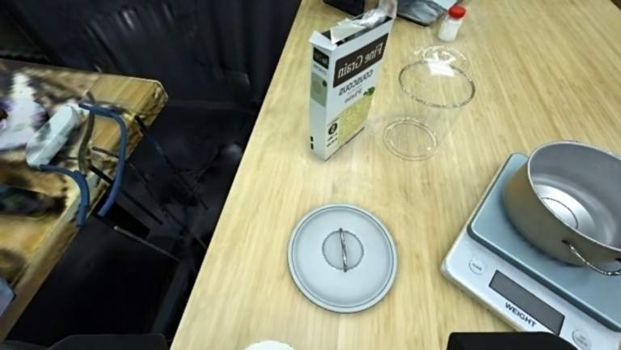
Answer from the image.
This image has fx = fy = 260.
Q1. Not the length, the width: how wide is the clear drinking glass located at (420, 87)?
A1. About 0.083 m.

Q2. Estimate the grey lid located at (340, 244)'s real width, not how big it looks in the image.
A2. About 0.120 m.

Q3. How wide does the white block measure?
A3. About 0.046 m.

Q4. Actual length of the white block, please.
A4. About 0.128 m.

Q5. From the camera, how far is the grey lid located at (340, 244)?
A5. About 0.296 m.

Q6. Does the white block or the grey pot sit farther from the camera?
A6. The white block.

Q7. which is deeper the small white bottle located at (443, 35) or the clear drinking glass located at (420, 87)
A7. The small white bottle.

